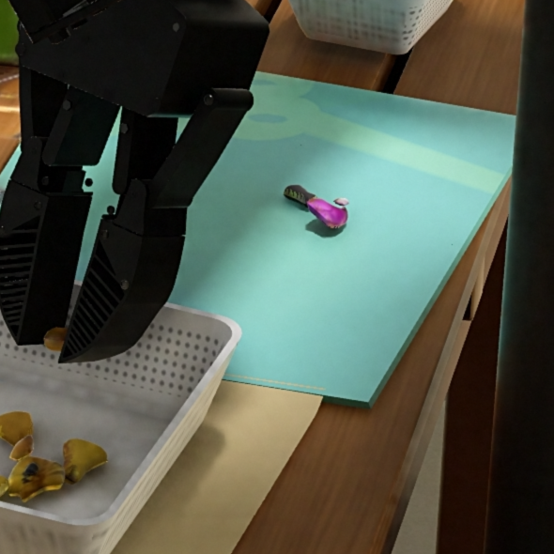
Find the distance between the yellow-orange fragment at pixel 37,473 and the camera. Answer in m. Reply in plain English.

From the lens, the yellow-orange fragment at pixel 37,473 is about 1.34 m away.

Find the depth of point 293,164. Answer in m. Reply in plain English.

Looking through the camera, point 293,164 is about 1.60 m away.

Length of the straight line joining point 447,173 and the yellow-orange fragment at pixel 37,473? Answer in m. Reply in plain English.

The straight-line distance between point 447,173 and the yellow-orange fragment at pixel 37,473 is 0.33 m.

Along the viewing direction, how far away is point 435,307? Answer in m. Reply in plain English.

Point 435,307 has a depth from the camera of 1.49 m.

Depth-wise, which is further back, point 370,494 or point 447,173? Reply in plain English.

Comparing point 447,173 and point 370,494, the more distant object is point 447,173.

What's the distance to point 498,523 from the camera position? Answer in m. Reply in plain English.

The camera is separated from point 498,523 by 1.41 m.

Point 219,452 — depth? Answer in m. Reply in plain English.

The range from the camera to point 219,452 is 1.38 m.

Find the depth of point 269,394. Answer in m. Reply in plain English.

Point 269,394 lies at roughly 1.42 m from the camera.

